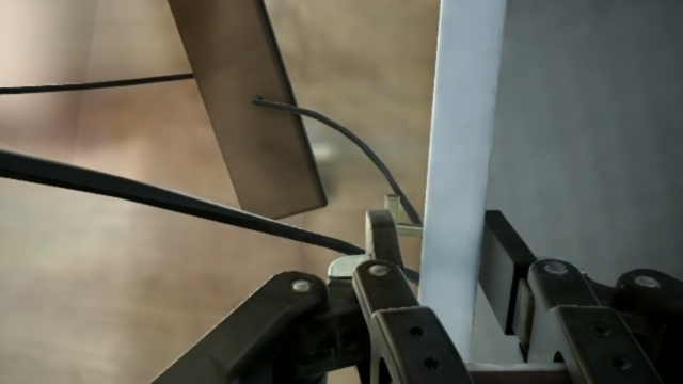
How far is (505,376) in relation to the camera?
93mm

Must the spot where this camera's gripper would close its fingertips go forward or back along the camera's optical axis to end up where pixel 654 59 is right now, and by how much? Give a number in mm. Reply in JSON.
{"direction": "forward", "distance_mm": 190}

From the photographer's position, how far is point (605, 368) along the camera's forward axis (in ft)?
0.280

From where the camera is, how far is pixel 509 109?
1.271 ft

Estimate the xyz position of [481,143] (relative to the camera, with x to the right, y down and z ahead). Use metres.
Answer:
(0.039, -0.013, 0.147)

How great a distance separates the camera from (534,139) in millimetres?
388

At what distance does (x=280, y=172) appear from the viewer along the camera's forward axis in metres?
0.484

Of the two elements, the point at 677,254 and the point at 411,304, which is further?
the point at 677,254

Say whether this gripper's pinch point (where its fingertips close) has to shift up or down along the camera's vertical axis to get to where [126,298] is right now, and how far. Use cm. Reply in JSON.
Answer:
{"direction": "down", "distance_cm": 11.6}

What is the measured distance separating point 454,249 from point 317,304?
57 millimetres

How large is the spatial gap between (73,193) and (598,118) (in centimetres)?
56.8

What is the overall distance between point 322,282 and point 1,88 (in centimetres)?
37.4

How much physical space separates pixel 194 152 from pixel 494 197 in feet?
1.111

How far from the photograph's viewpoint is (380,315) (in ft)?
0.324

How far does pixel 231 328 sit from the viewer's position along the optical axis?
0.335 feet

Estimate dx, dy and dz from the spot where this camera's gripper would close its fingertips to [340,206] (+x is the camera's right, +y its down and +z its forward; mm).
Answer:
(-29, 1, 394)

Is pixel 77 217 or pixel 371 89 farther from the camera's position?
pixel 77 217

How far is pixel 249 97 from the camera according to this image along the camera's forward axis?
1.555 feet

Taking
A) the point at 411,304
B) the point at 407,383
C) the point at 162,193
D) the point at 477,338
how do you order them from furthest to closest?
the point at 477,338 > the point at 162,193 > the point at 411,304 > the point at 407,383

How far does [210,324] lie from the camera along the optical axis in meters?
0.630

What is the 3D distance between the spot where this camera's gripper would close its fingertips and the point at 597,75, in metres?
0.268

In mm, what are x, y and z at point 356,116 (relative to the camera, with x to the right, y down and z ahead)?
(16, -77, 541)

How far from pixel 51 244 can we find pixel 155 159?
18.8 centimetres

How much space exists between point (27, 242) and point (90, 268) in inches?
3.57

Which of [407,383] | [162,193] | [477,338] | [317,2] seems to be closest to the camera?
[407,383]

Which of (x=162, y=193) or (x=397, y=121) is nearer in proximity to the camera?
(x=162, y=193)

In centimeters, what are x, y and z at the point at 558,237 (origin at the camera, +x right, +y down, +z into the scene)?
(16.5, 3.4, 40.0)
